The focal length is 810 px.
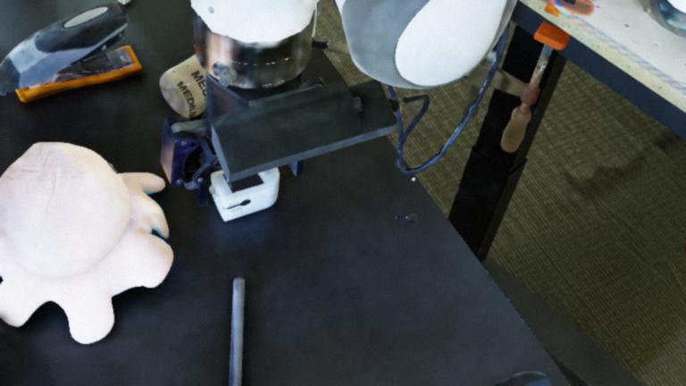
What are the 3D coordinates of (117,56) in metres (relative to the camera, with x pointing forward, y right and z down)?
(0.847, -0.234, -0.142)

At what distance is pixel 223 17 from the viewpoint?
1.790ft

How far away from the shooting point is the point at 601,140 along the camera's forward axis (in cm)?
185.8

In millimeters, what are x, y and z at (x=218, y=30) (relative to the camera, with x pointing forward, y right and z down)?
(553, -85, -110)

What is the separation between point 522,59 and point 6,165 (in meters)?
0.668

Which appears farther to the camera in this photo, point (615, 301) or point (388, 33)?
point (615, 301)

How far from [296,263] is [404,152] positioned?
107.5 cm

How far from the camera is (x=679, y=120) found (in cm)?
95.6

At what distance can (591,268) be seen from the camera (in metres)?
1.643

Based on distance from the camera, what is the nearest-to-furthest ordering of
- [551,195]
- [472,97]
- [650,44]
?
[650,44] < [472,97] < [551,195]

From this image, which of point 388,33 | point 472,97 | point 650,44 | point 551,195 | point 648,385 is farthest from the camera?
point 551,195

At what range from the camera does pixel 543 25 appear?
98.1cm

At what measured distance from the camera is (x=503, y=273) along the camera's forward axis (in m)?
1.481

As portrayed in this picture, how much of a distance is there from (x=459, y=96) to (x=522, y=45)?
2.682ft

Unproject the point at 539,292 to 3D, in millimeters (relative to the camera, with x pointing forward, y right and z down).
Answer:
(1596, 386, 195)

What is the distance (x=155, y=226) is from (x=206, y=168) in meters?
0.069

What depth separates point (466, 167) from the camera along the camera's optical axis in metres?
1.309

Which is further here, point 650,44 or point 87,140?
point 650,44

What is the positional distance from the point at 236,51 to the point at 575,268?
123.0cm

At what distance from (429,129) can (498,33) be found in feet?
4.364

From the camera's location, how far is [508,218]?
1699mm

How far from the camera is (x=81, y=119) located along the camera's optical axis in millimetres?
808
